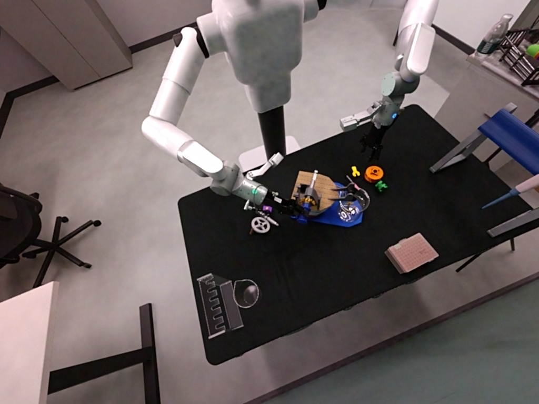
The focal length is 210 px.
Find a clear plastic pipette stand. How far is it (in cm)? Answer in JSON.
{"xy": [224, 283], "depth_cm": 73.5}
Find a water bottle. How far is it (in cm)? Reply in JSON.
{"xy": [488, 41], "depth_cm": 110.8}
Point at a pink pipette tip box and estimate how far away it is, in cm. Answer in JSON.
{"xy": [410, 258], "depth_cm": 65.5}
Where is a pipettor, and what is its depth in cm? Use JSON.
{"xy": [533, 184], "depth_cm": 55.0}
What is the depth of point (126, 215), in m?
1.872
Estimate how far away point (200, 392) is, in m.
1.235
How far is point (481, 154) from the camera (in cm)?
138.7
